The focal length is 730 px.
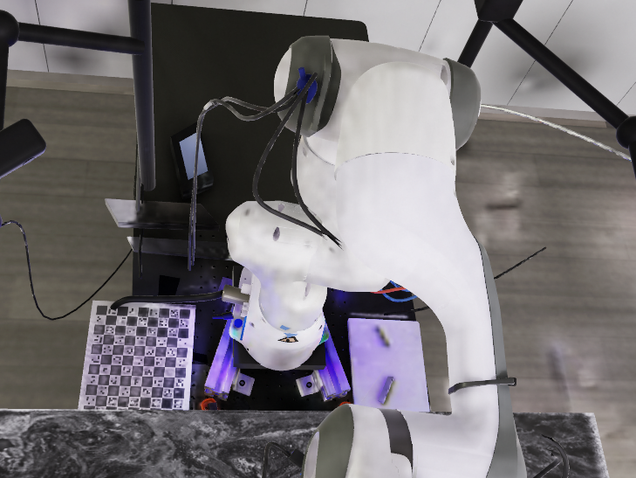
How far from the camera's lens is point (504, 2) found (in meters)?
1.121

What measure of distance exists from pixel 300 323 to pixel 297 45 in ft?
1.782

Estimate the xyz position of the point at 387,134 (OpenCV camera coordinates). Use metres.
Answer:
(0.060, -0.091, 0.645)

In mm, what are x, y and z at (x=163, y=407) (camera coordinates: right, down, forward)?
(-282, 308, 1308)

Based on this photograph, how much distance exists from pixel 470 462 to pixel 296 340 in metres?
0.681

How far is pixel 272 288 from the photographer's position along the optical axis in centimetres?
109.4

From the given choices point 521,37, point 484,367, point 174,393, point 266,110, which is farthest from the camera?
point 174,393

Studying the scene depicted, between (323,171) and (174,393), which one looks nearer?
(323,171)

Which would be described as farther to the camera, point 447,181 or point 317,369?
point 317,369

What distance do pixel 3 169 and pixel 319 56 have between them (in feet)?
1.207

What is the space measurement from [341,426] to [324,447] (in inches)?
0.88

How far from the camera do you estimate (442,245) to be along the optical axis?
63.4 cm

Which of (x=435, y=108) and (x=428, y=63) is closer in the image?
(x=435, y=108)

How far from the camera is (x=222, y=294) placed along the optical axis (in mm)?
1323

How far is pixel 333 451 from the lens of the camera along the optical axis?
0.571 m

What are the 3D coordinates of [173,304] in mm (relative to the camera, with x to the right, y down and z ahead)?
(-283, 128, 1410)

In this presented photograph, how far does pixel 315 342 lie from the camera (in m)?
1.319

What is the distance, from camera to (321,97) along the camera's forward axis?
726mm

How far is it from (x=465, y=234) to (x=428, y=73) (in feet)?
0.498

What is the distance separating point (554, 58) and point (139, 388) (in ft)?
2.916

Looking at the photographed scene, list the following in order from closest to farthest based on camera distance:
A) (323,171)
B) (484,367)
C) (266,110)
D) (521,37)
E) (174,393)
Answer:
1. (484,367)
2. (266,110)
3. (323,171)
4. (521,37)
5. (174,393)

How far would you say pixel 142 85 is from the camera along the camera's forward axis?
115.6 cm

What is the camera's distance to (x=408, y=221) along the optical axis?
626 mm
